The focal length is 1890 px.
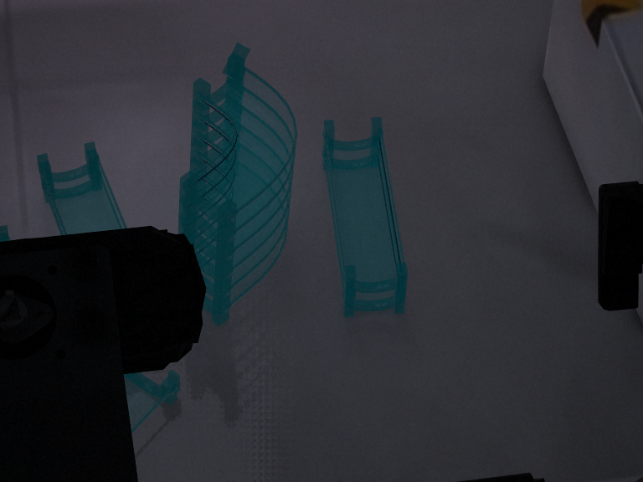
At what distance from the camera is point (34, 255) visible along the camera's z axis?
0.47 metres

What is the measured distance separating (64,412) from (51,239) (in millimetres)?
43

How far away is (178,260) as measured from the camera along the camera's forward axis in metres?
0.47

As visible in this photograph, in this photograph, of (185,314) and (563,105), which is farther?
(563,105)

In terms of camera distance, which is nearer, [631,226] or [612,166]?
[631,226]

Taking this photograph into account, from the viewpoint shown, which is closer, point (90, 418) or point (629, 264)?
point (90, 418)

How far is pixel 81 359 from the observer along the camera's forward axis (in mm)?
462

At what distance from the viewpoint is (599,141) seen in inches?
50.33

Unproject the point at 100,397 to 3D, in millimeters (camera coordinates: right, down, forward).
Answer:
(-54, 38, 461)

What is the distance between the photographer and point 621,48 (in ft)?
3.99

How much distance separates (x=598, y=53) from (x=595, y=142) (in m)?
0.07

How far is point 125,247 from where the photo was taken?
1.548ft

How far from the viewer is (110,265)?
18.41 inches

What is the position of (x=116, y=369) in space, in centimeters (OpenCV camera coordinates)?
(-5.0, 3.1, 46.3)

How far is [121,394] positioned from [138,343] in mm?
14

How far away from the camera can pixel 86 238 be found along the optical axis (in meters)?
0.47

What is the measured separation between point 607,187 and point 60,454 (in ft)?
1.74

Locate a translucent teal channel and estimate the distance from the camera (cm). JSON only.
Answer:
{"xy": [87, 207], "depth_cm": 127.4}
